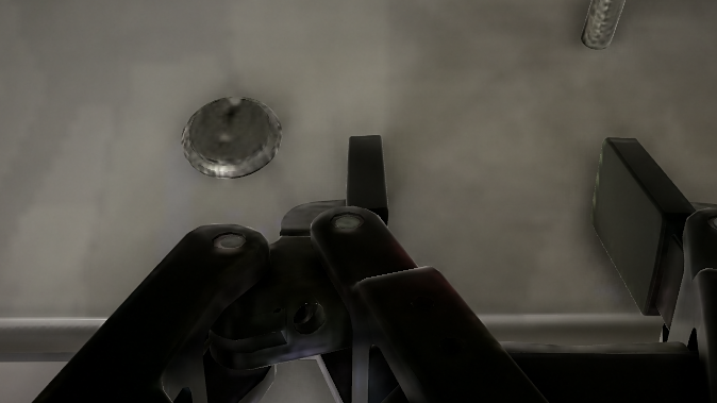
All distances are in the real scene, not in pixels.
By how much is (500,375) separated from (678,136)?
0.406ft

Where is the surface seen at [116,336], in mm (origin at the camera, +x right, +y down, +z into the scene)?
(-31, 17, 99)

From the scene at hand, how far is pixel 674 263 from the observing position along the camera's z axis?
134 mm

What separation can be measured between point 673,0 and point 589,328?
101mm

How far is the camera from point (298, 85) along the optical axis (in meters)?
0.200

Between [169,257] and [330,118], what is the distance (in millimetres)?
85

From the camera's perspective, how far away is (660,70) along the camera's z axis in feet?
0.653

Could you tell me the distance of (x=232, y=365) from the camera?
0.125 meters

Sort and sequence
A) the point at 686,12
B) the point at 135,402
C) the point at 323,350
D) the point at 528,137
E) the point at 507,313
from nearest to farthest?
the point at 135,402
the point at 323,350
the point at 507,313
the point at 528,137
the point at 686,12

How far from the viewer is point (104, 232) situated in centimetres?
17.7

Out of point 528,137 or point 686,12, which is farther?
point 686,12

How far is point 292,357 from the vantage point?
0.416 feet

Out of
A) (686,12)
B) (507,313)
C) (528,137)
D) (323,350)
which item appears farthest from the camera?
(686,12)

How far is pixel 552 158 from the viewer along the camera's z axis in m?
0.185

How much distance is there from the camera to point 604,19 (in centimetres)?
19.5

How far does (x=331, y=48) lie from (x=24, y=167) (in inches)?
3.24

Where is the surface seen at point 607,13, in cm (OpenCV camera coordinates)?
(6.3, -4.7, 19.3)

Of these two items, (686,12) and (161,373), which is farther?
(686,12)

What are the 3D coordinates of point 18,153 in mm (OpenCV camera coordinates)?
(-83, -12, 190)

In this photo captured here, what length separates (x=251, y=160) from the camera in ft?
0.604

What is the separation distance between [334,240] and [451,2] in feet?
0.382

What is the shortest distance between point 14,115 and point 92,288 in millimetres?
57

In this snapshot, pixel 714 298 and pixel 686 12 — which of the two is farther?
pixel 686 12
